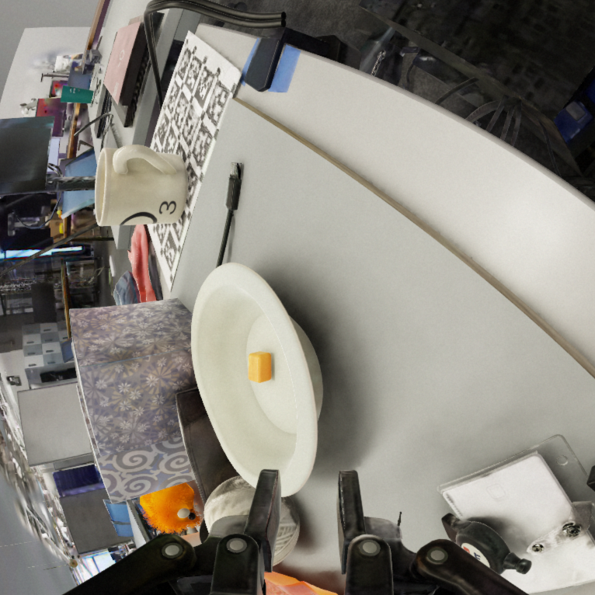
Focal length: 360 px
For this photo, is the beige mug at (144,172) or the beige bowl at (234,295) closer to the camera? Answer: the beige bowl
Find the depth of the orange fluffy toy at (178,502). Measure in meters. Answer: 0.419 m
For this image, is the point at (111,401) less than 0.5 m away from the camera? Answer: yes
How much is the distance from the beige bowl at (234,295) to the beige mug at (144,172)? Measure in meters. Answer: 0.191 m
